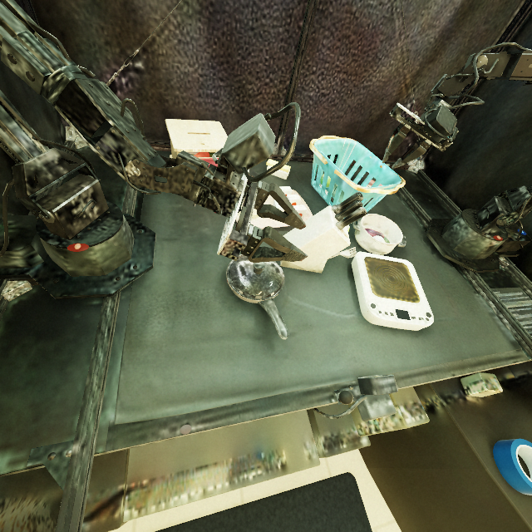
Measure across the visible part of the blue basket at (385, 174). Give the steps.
Actual span ≈ 25.1 cm
Opposite edges: (309, 145), (378, 201)
Span in the image = √((378 - 309)² + (201 - 145)²) = 89 px
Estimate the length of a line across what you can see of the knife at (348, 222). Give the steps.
Actual span ≈ 6.5 cm
Opposite edges: (340, 231), (364, 208)
Span in the image = √((364 - 340)² + (231 - 208)²) = 33 px
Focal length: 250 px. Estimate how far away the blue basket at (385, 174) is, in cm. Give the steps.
Distance from the camera = focal length × actual span / span in the image = 250 × 25.1 / 89 = 70.5 cm
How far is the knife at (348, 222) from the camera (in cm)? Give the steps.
Distance from the camera = focal length × actual span / span in the image = 250 × 6.5 / 33 = 49.2 cm
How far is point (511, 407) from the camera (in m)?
0.69
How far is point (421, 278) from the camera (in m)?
0.65
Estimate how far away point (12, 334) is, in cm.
38.9
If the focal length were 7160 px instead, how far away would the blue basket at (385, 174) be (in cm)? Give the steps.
Distance from the camera = focal length × actual span / span in the image = 7160 × 25.1 / 89 = 2019.3 cm
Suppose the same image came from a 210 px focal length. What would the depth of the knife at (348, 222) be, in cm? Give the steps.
Distance from the camera = focal length × actual span / span in the image = 210 × 6.5 / 33 = 41.4 cm
